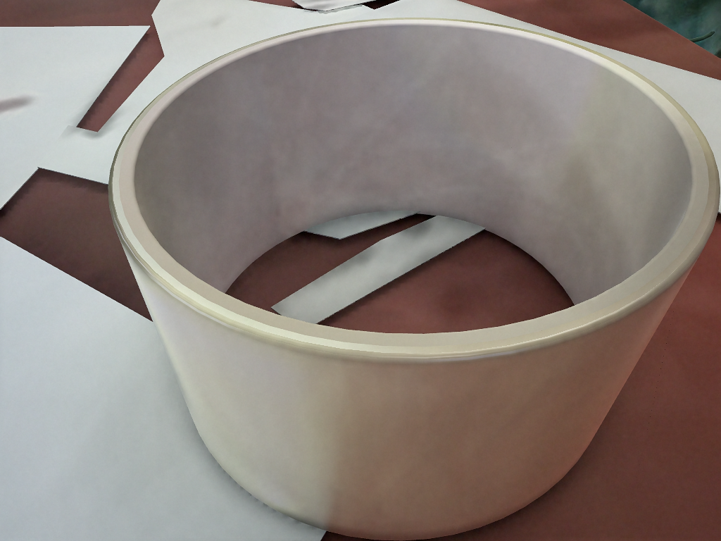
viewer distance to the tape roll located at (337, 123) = 12.4 cm
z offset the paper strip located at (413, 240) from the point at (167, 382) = 2.6 cm
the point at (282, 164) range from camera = 12.4 cm
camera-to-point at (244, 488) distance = 9.4 cm
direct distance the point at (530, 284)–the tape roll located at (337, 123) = 5.9 cm
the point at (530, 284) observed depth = 12.8 cm
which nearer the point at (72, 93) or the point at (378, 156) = the point at (378, 156)
